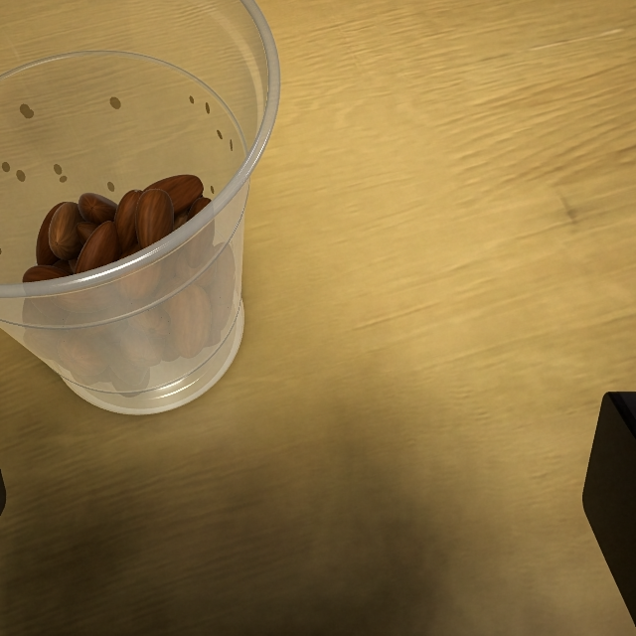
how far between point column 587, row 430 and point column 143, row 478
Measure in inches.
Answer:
5.7
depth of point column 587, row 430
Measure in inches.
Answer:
9.8
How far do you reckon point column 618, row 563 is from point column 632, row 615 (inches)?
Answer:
0.3
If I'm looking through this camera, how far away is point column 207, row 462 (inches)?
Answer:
9.6
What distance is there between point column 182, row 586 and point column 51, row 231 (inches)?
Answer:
4.4
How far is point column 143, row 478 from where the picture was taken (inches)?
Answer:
9.5
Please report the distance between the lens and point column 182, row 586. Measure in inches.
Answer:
9.0
